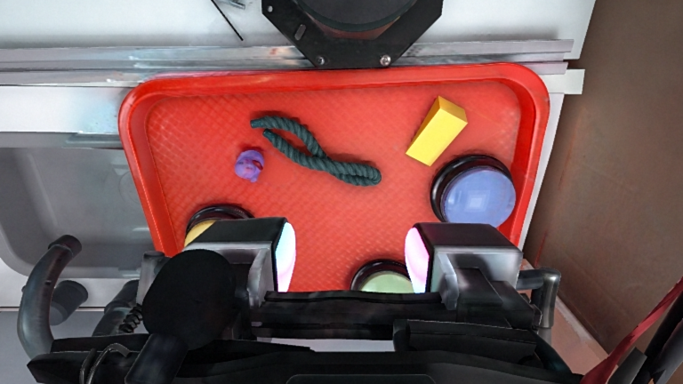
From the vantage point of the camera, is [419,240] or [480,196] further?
[480,196]

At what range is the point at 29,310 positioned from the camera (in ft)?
0.933

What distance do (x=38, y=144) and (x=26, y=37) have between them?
4.04 inches

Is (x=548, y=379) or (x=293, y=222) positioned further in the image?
(x=293, y=222)

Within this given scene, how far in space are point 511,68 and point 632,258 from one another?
0.189m

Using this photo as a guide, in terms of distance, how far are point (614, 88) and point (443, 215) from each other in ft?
0.612

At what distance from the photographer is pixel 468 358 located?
0.223 feet

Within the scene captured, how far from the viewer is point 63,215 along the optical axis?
460 mm

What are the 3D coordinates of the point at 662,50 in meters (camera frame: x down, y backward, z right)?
(-0.107, -0.259, 0.242)

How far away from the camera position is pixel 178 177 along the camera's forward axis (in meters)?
0.368

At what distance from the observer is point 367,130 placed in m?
0.349

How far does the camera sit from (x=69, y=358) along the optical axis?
2.64 inches

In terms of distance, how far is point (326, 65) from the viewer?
0.302 metres

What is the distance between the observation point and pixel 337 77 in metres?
0.313

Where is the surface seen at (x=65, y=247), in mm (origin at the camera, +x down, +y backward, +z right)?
(52, -322, -259)

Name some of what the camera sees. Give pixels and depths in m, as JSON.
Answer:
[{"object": "blue button", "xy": [472, 186], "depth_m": 0.335}, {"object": "purple rubber duck", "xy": [252, 160], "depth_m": 0.337}, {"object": "dark green rope", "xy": [374, 178], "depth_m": 0.355}, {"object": "yellow wedge block", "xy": [430, 131], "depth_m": 0.334}]

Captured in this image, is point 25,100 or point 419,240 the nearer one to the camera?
point 419,240

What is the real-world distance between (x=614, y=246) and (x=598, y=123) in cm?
11.4
